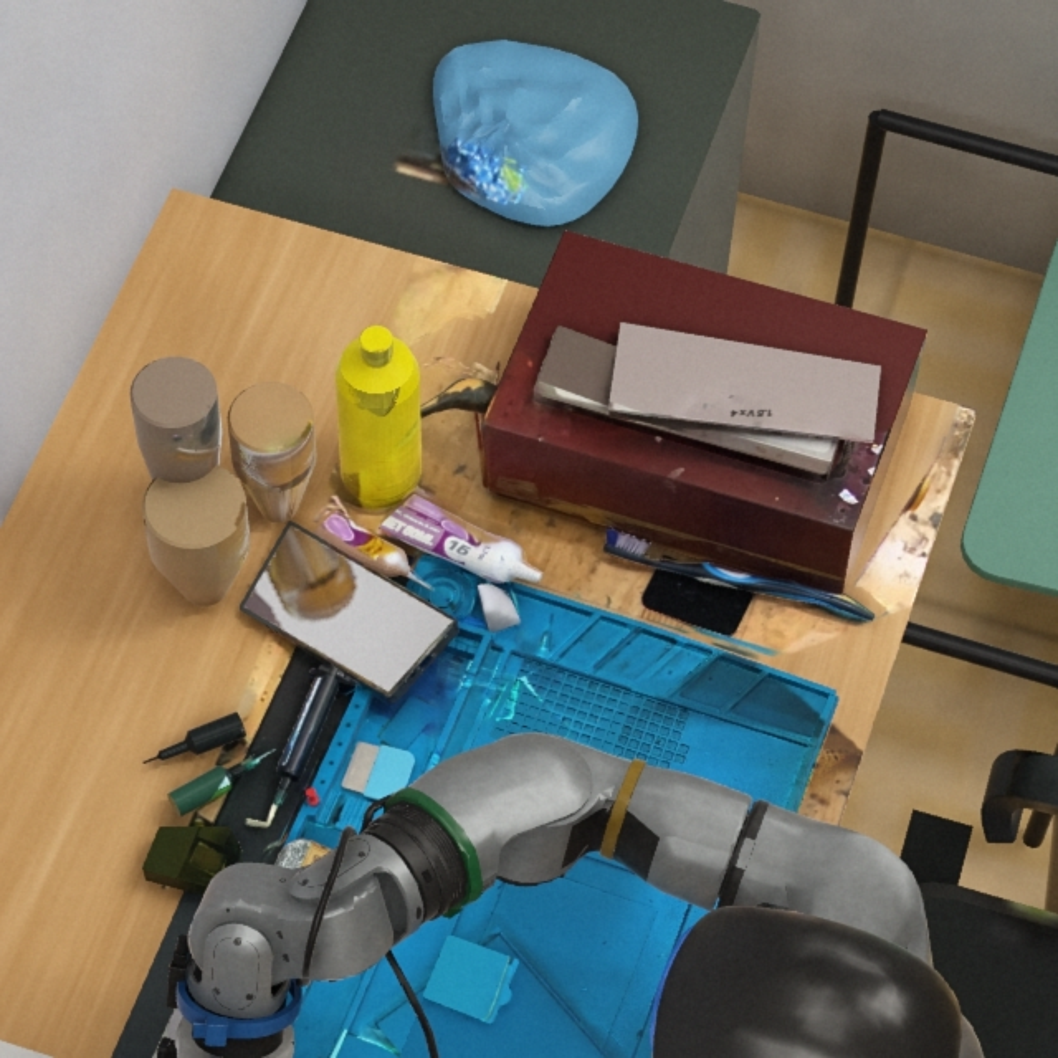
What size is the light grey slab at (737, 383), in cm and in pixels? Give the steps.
True size ≈ 17.9 cm
Edges: (615, 366), (877, 404)
Apparent size = √((877 − 615)² + (404 − 366)²) = 265 px
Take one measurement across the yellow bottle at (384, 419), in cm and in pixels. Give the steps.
True size ≈ 5.6 cm
Edges: (337, 421), (419, 419)
Apparent size = √((419 − 337)² + (421 − 419)²) = 82 px
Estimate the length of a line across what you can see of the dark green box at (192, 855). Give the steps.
True size ≈ 4.3 cm
Edges: (192, 826), (192, 892)
Apparent size = 892 − 826 = 66 px
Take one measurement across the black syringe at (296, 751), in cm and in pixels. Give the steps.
True size ≈ 12.3 cm
Edges: (259, 828), (338, 668)
Apparent size = √((338 − 259)² + (828 − 668)²) = 178 px
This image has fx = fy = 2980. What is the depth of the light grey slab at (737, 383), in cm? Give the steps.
Distance = focal length × true size ÷ apparent size = 2980 × 17.9 ÷ 265 = 201.3 cm
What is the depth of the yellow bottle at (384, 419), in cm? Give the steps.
Distance = focal length × true size ÷ apparent size = 2980 × 5.6 ÷ 82 = 203.5 cm
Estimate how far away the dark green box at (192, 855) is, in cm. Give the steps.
Distance = focal length × true size ÷ apparent size = 2980 × 4.3 ÷ 66 = 194.2 cm
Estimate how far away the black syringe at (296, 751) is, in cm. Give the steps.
Distance = focal length × true size ÷ apparent size = 2980 × 12.3 ÷ 178 = 205.9 cm
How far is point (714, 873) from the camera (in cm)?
159.3
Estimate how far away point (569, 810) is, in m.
1.594
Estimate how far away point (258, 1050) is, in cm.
157.1
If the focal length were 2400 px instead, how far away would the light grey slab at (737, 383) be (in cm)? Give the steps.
Distance = focal length × true size ÷ apparent size = 2400 × 17.9 ÷ 265 = 162.1 cm
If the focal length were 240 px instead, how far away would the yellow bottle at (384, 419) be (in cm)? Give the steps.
Distance = focal length × true size ÷ apparent size = 240 × 5.6 ÷ 82 = 16.4 cm
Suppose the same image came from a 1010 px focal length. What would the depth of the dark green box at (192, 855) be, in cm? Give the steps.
Distance = focal length × true size ÷ apparent size = 1010 × 4.3 ÷ 66 = 65.8 cm
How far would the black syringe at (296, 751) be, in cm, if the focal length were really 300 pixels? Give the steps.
Distance = focal length × true size ÷ apparent size = 300 × 12.3 ÷ 178 = 20.7 cm
